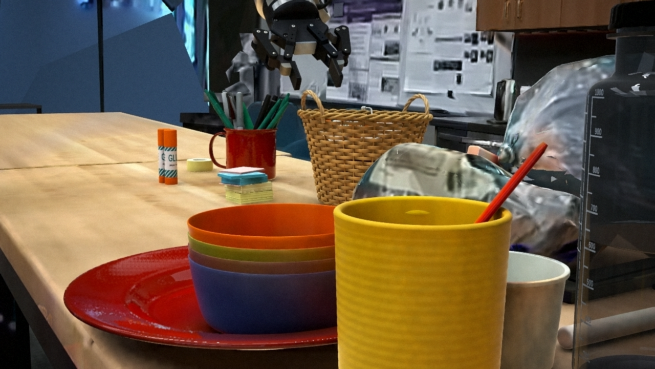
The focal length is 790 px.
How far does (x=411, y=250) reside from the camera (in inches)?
14.21

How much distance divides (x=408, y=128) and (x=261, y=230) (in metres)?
0.455

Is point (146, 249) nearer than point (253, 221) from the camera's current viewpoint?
No

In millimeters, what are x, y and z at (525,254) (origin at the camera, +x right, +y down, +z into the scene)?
(125, 44, 501)

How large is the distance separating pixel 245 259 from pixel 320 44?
0.673 meters

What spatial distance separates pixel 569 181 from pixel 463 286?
1.041ft

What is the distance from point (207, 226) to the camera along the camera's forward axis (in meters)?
0.542

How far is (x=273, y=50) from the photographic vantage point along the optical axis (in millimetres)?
1061

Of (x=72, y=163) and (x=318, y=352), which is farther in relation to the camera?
(x=72, y=163)

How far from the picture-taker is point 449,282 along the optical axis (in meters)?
0.363

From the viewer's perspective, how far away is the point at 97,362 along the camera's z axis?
1.638 feet

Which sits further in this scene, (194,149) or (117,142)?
(117,142)

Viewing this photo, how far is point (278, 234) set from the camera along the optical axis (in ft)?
1.879

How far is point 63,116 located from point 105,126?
490 millimetres

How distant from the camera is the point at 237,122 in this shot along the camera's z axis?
4.134 feet

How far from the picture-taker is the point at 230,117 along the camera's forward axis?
125.9 cm

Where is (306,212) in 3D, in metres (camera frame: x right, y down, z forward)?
(-0.015, 0.020, 0.572)

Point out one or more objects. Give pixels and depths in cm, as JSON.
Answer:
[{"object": "red plate", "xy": [155, 308], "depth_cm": 55.0}, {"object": "green bowl", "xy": [249, 254], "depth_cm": 46.0}, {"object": "wicker basket", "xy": [312, 127], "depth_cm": 100.4}, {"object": "orange bowl", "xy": [273, 227], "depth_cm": 57.3}]
